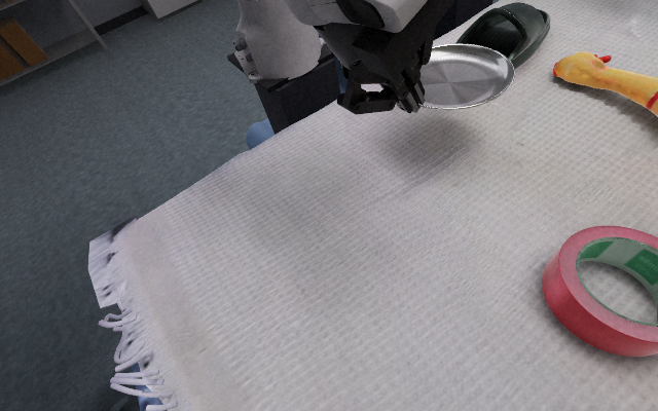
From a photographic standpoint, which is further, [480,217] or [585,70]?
[585,70]

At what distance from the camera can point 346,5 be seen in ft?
0.599

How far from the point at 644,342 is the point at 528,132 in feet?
0.934

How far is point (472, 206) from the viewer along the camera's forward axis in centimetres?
37.8

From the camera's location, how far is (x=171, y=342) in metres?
0.345

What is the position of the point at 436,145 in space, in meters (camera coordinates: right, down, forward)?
(0.153, -0.085, 0.447)

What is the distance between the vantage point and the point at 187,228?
0.440 metres

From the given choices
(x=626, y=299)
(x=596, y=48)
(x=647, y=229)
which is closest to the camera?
(x=626, y=299)

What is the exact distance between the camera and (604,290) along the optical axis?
29.7 centimetres

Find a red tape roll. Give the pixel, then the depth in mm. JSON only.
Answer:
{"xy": [622, 332], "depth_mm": 238}

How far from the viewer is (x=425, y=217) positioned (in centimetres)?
38.1

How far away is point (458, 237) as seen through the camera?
35.7 centimetres

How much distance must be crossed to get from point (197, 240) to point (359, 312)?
0.238 meters

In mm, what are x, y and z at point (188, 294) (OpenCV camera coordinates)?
(-168, 107, 377)

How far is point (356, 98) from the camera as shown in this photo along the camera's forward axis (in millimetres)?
294

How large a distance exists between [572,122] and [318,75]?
0.441 meters

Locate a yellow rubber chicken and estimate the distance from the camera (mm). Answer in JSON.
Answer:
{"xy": [623, 80], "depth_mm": 409}

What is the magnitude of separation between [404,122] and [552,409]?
38.0 centimetres

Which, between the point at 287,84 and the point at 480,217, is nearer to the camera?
the point at 480,217
